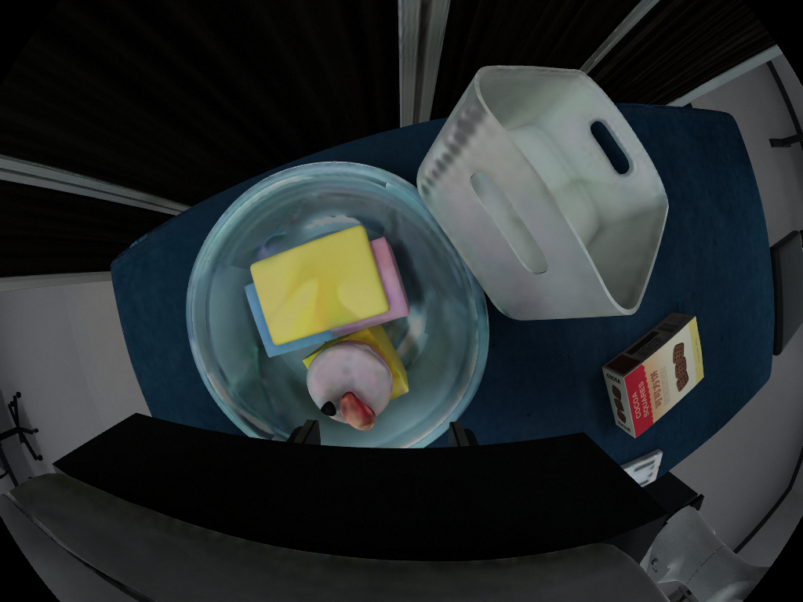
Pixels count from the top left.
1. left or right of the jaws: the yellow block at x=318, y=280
left
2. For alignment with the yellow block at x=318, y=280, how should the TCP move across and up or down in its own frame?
5.4 cm to the left, 9.8 cm up
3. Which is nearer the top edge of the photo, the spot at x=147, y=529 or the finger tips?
the finger tips
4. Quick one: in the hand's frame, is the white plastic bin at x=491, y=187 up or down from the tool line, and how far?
17.7 cm up
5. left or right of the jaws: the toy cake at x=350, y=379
left
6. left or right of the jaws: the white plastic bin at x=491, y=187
right
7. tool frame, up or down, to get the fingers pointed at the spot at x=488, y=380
down
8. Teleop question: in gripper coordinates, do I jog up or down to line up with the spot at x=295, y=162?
up
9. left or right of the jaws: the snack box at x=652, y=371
right
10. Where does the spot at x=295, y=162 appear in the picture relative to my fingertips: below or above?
above
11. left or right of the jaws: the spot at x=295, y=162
left
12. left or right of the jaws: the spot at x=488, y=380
right
